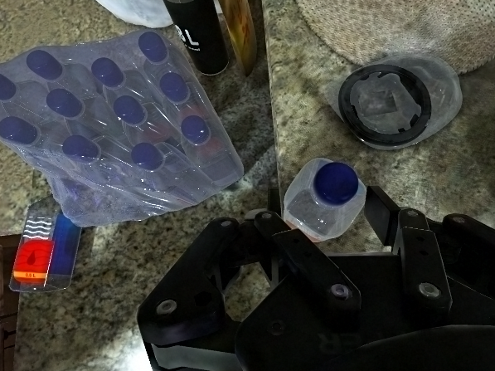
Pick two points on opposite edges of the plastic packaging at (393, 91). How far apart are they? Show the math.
Actual size ≈ 13.3 cm
Opposite edges: (379, 59), (417, 142)
Size in pixels = √((417 - 379)² + (142 - 59)²) = 91 px
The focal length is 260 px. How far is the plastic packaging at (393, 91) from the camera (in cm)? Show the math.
Distance from the camera = focal length · actual size / size in pixels = 260 · 13.3 / 91 = 38.0 cm
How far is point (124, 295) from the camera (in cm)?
44.6
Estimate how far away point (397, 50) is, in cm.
38.9
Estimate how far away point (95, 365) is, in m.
0.427
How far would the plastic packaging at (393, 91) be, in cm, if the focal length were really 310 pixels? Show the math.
Distance from the camera = focal length · actual size / size in pixels = 310 · 13.3 / 91 = 45.3 cm
